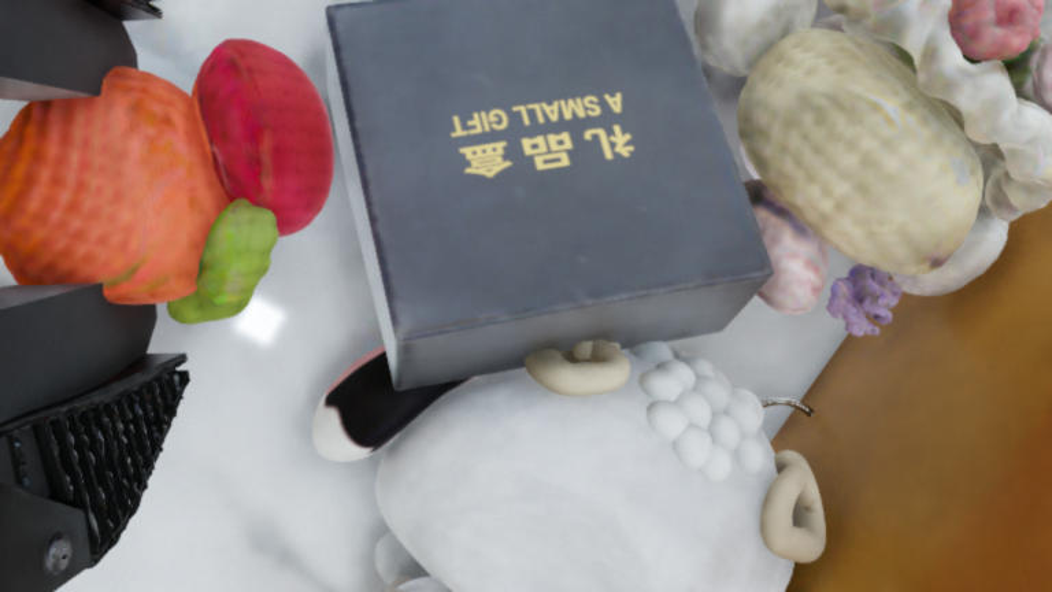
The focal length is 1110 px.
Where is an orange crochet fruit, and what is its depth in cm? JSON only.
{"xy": [89, 174], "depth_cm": 17.2}
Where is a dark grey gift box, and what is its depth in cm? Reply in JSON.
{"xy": [502, 154], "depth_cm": 21.0}
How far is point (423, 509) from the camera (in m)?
0.211
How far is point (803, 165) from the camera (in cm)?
21.2
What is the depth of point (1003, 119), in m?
0.195
